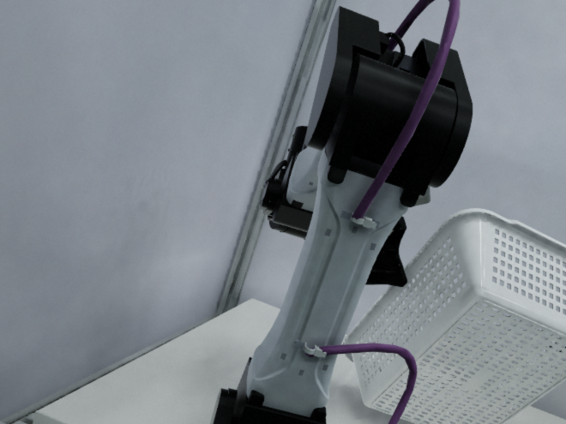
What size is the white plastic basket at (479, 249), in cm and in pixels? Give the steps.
Real span ~ 31.9 cm
Edges: (409, 421), (561, 243)
Apparent span = sqrt((561 - 409)**2 + (421 - 243)**2) = 234 px
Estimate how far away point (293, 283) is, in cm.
45.4
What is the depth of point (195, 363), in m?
0.88
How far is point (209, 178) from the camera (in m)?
1.02
